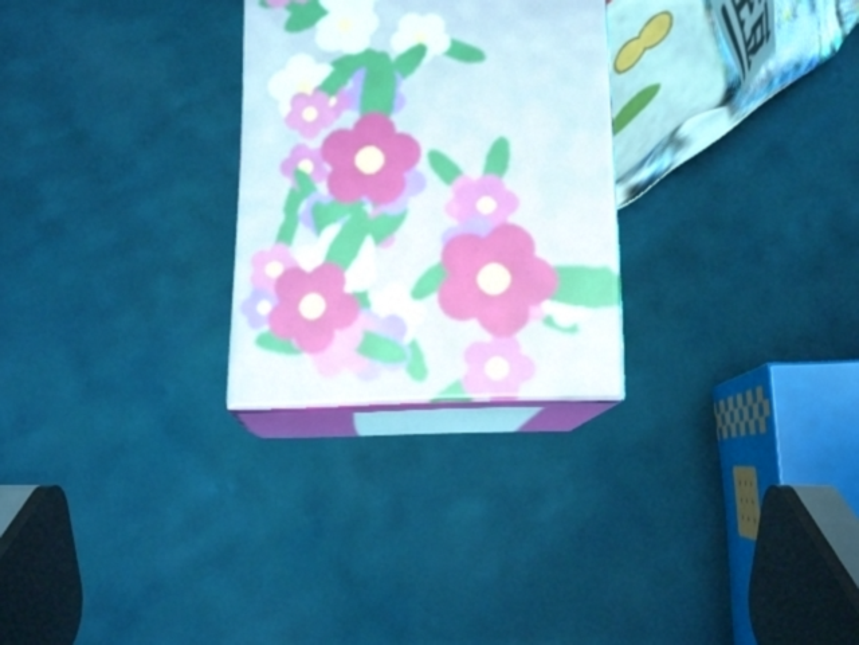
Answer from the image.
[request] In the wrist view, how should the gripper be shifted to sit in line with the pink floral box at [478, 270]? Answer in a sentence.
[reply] For the TCP to aim directly at the pink floral box at [478, 270], the required in-plane correction is 0.009 m to the right and 0.025 m up.
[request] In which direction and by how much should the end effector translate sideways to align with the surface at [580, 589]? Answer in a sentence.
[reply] The side offset from the fingertips to the surface at [580, 589] works out to 0.047 m to the right.
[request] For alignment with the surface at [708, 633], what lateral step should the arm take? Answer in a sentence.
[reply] The side offset from the fingertips to the surface at [708, 633] works out to 0.084 m to the right.
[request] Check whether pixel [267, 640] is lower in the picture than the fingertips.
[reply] Yes.
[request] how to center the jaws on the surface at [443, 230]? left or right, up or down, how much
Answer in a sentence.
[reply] Along its own axes, the gripper should go toward the surface at [443, 230] by 0.004 m to the right and 0.030 m up.
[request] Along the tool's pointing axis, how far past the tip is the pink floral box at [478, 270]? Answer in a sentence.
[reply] The axial distance from the jaws to the pink floral box at [478, 270] is 0.028 m.
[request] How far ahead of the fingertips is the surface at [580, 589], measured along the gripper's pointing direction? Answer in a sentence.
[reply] Depth-wise, along the approach, the surface at [580, 589] lies in front of the fingers by 0.124 m.
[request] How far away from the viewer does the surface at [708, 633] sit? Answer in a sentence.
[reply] The distance from the camera to the surface at [708, 633] is 0.277 m.
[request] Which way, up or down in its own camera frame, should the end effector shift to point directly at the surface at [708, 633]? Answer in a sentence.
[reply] To aim directly at the surface at [708, 633], the end effector must shift, in its own camera frame, down.
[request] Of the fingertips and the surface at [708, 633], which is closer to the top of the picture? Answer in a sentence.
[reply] The fingertips are nearer the top of the picture than the surface at [708, 633].
